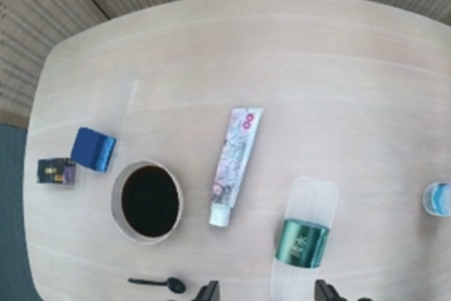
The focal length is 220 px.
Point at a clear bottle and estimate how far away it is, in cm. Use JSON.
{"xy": [288, 292], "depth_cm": 26.1}
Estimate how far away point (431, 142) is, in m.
0.334
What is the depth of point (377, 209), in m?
0.327
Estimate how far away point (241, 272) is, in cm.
32.2
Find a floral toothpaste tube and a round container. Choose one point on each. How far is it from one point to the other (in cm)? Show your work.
Floral toothpaste tube: pixel (239, 141), depth ≈ 32.1 cm
Round container: pixel (144, 185), depth ≈ 30.1 cm
Offset in the image plane ≈ 15.4 cm
Depth offset = 32.1 - 30.1 = 2.0 cm
Straight-line distance = √(offset in the image plane² + depth offset²) = √(15.4² + 2.0²) = 15.5 cm
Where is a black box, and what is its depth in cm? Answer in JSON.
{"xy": [48, 168], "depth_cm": 31.1}
